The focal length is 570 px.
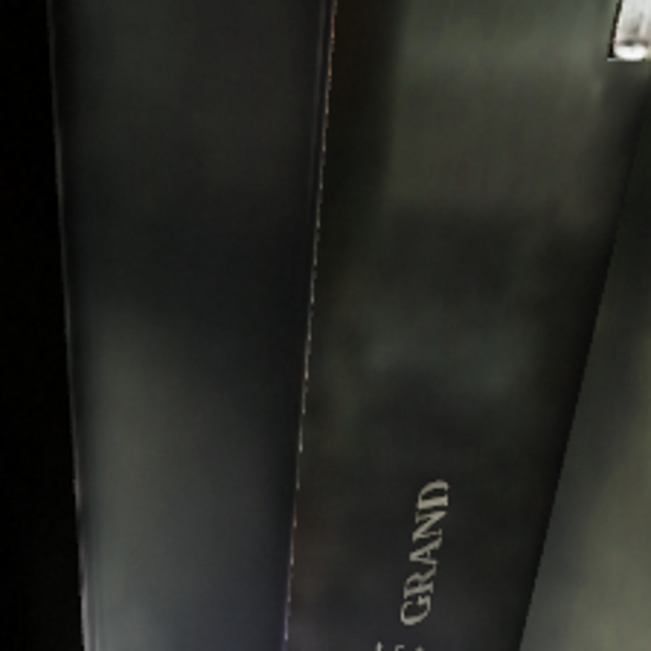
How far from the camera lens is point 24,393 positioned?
0.123 meters

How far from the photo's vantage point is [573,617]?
0.197 m

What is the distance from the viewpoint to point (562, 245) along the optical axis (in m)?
0.147

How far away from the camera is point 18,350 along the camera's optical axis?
118 mm

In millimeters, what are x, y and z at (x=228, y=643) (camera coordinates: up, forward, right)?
(-36, 74, -13)

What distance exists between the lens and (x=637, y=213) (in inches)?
5.88

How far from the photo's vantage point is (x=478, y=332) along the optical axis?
0.482 ft

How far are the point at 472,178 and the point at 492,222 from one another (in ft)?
0.040

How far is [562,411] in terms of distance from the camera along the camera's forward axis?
0.172 meters

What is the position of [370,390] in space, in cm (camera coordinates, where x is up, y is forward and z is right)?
(-1.2, 13.9, 0.7)

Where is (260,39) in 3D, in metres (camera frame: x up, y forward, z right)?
(0.024, 0.045, -0.006)

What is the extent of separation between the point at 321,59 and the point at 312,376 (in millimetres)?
83

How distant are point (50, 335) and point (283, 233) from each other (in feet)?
0.317

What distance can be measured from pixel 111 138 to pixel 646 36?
5.08 inches

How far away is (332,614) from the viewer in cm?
16.5

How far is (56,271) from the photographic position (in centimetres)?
12.4
